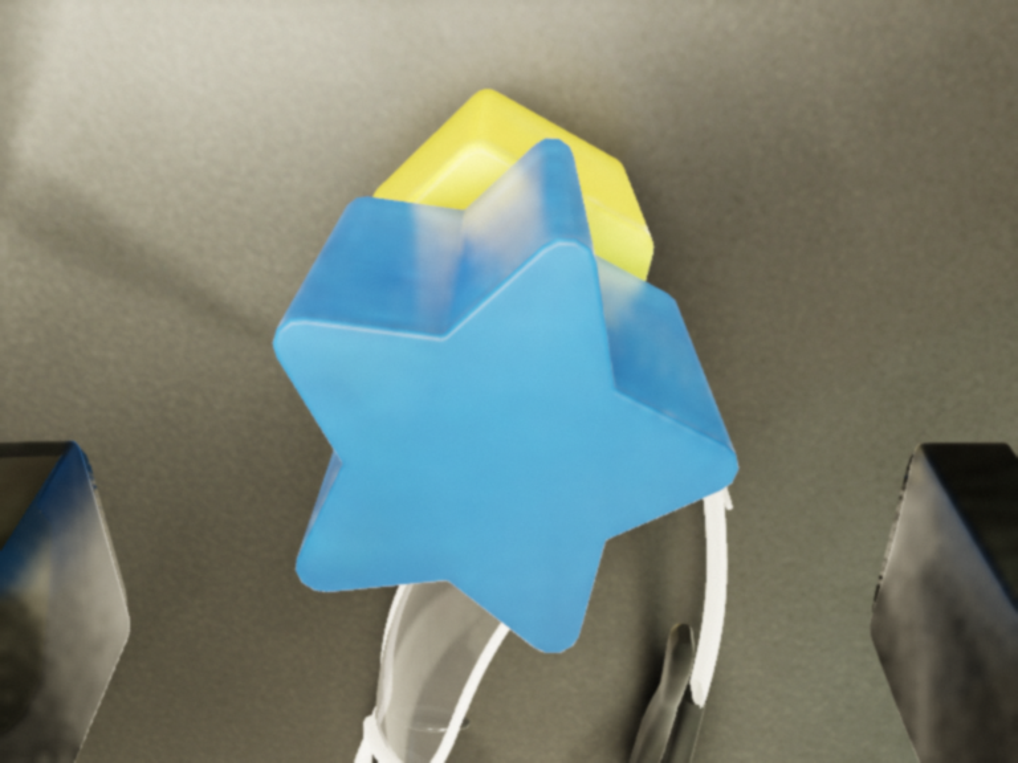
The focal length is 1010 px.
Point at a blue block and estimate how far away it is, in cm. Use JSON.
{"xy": [465, 330], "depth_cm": 8.6}
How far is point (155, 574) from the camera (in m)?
0.194
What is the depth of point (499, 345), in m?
0.086
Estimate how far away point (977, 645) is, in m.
0.068
